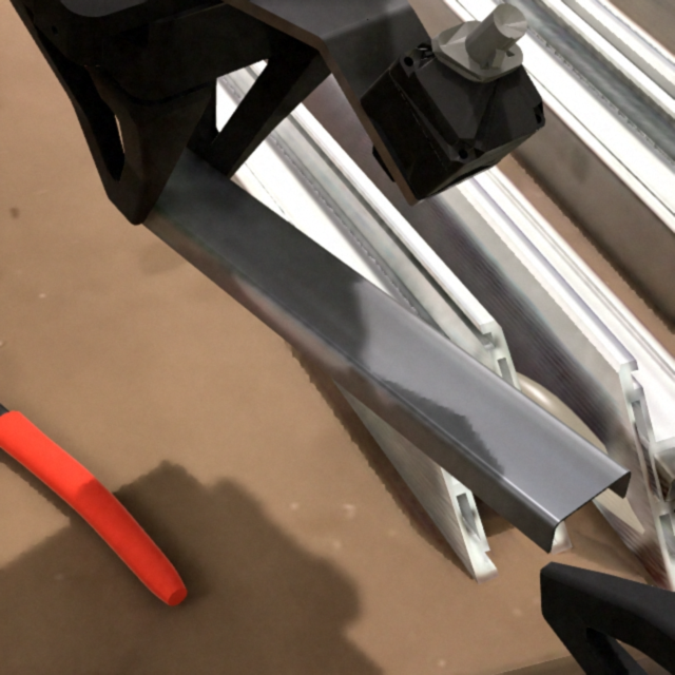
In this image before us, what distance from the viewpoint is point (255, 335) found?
1.565 feet

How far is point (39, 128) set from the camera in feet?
1.900

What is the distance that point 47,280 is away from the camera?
19.58 inches

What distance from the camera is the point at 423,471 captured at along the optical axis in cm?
40.8

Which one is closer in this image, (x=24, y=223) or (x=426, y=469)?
(x=426, y=469)

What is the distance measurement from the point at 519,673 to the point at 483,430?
0.109 metres

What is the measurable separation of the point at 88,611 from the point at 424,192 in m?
0.186

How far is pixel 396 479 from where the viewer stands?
0.425m

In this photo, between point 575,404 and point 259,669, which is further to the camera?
point 575,404

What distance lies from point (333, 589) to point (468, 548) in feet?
0.141

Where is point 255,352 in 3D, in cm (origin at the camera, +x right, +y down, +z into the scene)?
(-3.0, 0.6, 47.0)

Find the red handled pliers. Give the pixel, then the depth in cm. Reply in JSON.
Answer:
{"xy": [83, 501], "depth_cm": 40.1}

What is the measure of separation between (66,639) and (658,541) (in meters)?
0.177

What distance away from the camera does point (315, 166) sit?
19.37 inches

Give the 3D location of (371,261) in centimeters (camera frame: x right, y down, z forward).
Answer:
(1.2, -2.7, 45.8)

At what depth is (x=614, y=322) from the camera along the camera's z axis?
43.5cm

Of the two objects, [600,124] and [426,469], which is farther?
[600,124]

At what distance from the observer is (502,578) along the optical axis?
1.298 ft
